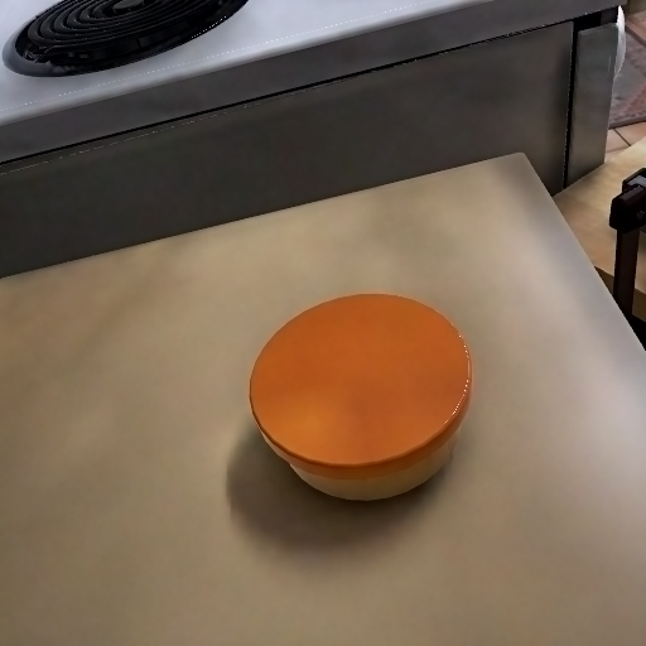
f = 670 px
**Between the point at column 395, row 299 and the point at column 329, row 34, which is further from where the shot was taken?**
point at column 329, row 34

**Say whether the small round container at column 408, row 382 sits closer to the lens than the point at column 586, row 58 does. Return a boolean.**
true

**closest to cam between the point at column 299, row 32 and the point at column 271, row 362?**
point at column 271, row 362

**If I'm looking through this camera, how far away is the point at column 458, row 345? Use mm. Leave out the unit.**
228

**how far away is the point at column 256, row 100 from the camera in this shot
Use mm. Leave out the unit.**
533

